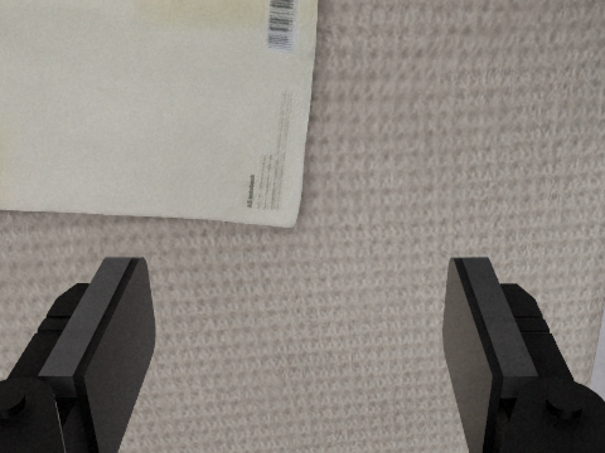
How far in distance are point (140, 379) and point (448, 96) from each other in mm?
285

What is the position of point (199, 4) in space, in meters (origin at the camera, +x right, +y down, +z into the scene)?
(-0.050, -0.107, 0.346)

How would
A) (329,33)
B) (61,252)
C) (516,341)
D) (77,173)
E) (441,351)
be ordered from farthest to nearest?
(441,351)
(61,252)
(77,173)
(329,33)
(516,341)

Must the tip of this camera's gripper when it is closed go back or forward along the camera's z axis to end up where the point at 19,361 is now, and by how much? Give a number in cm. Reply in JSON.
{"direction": "back", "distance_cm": 2.5}

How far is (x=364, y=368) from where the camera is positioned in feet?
1.518

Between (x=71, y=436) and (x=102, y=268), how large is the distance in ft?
0.115

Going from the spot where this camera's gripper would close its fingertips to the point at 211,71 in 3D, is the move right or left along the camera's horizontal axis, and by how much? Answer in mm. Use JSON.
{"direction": "left", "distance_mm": 45}

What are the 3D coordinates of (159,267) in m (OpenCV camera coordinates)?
(-0.084, 0.024, 0.423)

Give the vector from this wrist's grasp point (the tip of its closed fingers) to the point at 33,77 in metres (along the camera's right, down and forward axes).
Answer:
(-0.134, -0.090, 0.225)

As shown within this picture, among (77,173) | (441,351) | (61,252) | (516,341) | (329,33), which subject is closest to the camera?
(516,341)

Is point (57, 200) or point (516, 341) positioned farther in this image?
point (57, 200)

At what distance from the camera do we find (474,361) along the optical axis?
11.3cm

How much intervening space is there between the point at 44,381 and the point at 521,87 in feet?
1.077

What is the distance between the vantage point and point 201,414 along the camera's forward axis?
47.7cm

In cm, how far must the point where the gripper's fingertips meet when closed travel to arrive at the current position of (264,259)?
28.5

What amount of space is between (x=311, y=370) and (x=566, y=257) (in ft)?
0.573

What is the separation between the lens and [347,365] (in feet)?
1.513

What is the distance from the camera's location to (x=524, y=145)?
1.290 feet

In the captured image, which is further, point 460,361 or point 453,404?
point 453,404

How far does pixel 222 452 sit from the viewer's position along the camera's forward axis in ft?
1.618

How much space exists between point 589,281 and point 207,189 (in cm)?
24.0

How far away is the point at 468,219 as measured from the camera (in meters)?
0.414

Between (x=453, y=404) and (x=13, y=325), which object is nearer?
(x=13, y=325)

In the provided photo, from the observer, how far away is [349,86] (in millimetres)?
375

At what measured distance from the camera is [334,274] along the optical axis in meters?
0.429

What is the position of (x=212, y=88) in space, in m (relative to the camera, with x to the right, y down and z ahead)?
(-0.046, -0.071, 0.368)

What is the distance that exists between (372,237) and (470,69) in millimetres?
110
